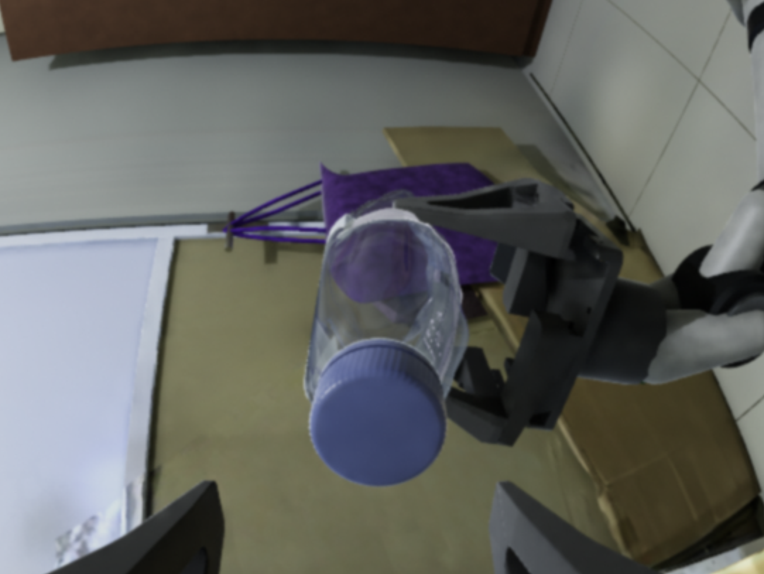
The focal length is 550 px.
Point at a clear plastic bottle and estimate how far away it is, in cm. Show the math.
Location: (367, 258)
Edge pixels: (316, 299), (461, 291)
Size in the image = √((461 − 316)² + (299 − 291)²) = 145 px
True size ≈ 4.4 cm
Depth = focal length × true size / size in the image = 550 × 4.4 / 145 = 16.7 cm
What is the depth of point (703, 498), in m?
0.810
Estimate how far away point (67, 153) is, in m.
1.259
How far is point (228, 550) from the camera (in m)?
0.768
